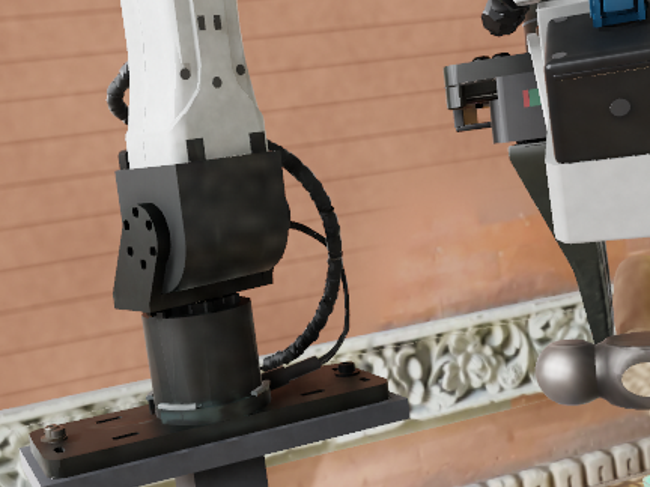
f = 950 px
(1) Is the distance from the camera to the surface at (580, 366) greater than the distance to the surface at (136, 275)? Return a boolean.
Solution: false
(2) Seen from the camera, which is farther off, the surface at (330, 355) or the surface at (646, 278)?
Solution: Probably the surface at (330, 355).
(3) Check: the surface at (57, 439) nearer than 27 inches to camera? Return a boolean.
Solution: true
(4) What depth does the camera see the surface at (167, 352) at? Round it.
Solution: I'd estimate 20 inches.
(5) Depth to the surface at (154, 341), please. Round it.
Solution: The depth is 20 inches.
(6) How far would I have to move to get from the surface at (167, 352) to the surface at (57, 439) in a straight line? Round it.
Solution: The distance is about 3 inches.
